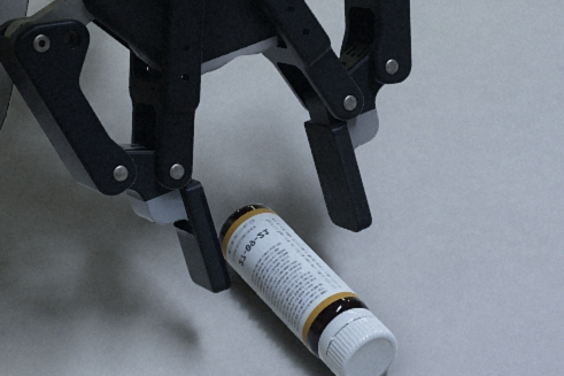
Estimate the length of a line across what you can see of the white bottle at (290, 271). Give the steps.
Real size ≈ 2.4 cm
Edge pixels: (263, 299), (312, 250)
Size in pixels = √((312 − 263)² + (299 − 250)²) = 69 px
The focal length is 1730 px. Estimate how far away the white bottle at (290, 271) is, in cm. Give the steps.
Distance from the camera = focal length × real size / size in pixels = 1730 × 2.4 / 69 = 60.2 cm
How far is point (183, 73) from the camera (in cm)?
53.7
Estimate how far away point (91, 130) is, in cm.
53.1
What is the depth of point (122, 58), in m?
0.714
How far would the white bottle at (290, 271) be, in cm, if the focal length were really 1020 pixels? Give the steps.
Distance from the camera = focal length × real size / size in pixels = 1020 × 2.4 / 69 = 35.5 cm
